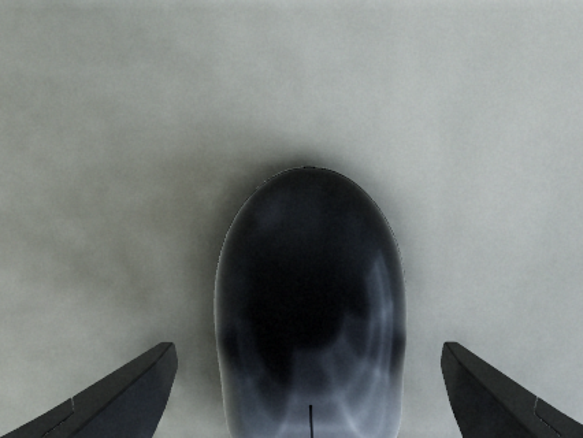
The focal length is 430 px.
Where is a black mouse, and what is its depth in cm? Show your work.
Position in the image: (274, 297)
Opposite edges: (214, 302), (406, 302)
Apparent span = 406 − 214 = 192 px
Actual span ≈ 5.2 cm
Distance = focal length × actual span ÷ apparent span = 430 × 5.2 ÷ 192 = 11.6 cm
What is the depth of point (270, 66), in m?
0.115
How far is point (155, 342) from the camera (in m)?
0.154
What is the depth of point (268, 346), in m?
0.110
